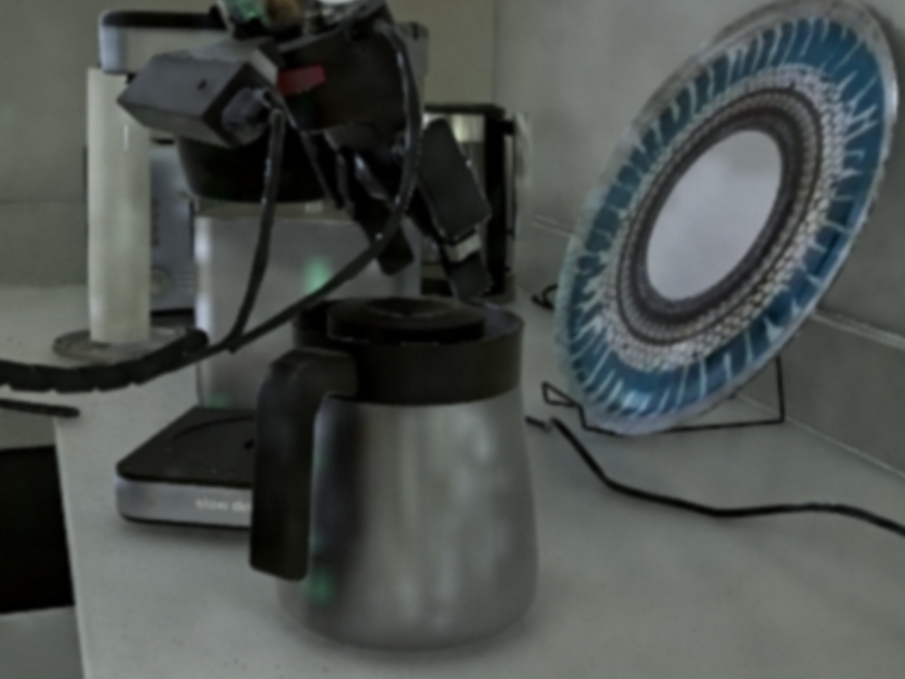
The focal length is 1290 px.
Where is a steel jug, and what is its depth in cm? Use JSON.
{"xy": [404, 438], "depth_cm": 68.1}
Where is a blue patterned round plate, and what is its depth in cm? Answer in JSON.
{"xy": [712, 186], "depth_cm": 117.0}
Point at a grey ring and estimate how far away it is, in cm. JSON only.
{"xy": [91, 350], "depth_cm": 136.7}
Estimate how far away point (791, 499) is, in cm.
96.9
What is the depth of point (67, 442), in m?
1.060
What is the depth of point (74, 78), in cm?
172.0
